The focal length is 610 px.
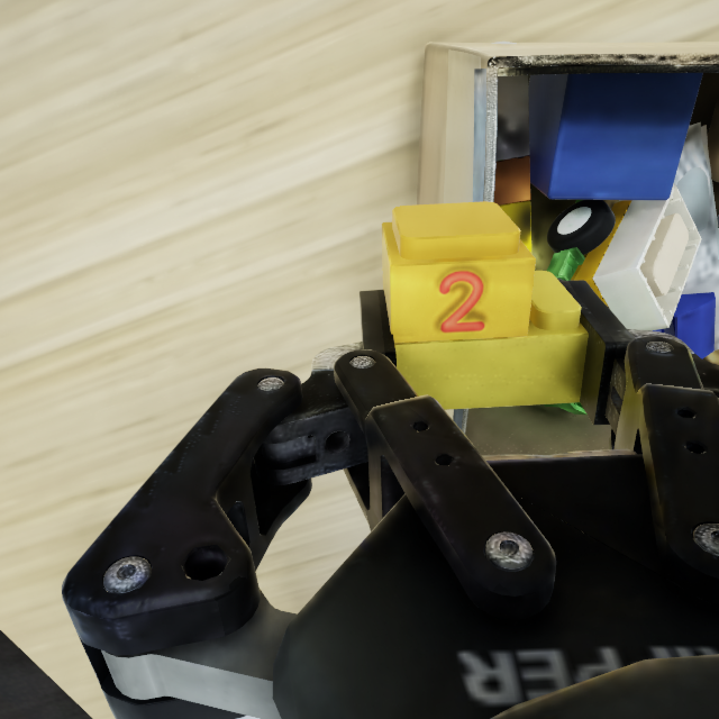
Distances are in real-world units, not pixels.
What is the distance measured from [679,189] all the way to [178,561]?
28.7 centimetres

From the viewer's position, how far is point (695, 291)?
0.31 metres

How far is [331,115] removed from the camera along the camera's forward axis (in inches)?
11.23

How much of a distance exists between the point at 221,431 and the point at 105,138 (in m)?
0.23

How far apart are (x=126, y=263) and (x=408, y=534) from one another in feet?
0.90

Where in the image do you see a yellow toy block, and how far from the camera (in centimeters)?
[447, 269], 13.2 centimeters

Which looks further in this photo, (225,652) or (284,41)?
(284,41)

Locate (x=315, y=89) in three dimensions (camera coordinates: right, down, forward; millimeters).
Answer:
(-20, -124, 280)

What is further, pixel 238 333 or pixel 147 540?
pixel 238 333

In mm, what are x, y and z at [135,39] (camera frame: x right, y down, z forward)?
(-98, -140, 267)

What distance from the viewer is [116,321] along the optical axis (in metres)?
0.33

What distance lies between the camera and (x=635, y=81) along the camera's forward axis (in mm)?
229

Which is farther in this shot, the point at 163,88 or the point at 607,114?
the point at 163,88

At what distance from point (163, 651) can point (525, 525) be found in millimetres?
49

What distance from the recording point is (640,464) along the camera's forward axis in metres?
0.10

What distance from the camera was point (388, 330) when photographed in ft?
0.46

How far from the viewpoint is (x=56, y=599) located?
17.23 inches

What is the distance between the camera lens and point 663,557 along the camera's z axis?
0.250 feet
